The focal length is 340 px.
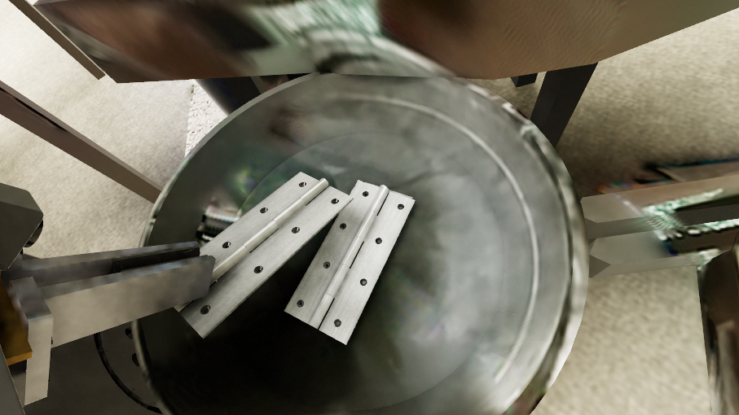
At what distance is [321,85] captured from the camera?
0.32 metres

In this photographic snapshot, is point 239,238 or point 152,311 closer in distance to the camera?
point 152,311

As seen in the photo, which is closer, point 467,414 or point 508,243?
point 467,414

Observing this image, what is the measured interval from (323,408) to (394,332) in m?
0.07

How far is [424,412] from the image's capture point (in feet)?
0.67

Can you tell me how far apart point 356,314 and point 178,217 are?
0.556 ft

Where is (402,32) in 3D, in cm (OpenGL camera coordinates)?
(2.5, 13.2, -25.2)

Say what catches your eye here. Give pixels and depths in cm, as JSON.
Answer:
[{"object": "grey metal hinge", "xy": [228, 263], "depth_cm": 20.7}]

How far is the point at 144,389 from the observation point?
16.81 inches

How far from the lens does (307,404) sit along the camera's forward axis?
229mm

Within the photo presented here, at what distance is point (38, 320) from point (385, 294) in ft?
0.66

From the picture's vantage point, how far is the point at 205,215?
0.30 m

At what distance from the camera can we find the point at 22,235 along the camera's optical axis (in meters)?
0.11

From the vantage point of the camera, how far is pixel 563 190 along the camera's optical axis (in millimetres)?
215

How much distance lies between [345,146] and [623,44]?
0.768ft

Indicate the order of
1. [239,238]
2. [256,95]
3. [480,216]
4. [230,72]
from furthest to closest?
[256,95]
[230,72]
[480,216]
[239,238]

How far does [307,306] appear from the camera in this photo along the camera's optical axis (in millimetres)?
261

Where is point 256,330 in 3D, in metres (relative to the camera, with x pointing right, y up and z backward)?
(-0.090, -0.097, -0.263)
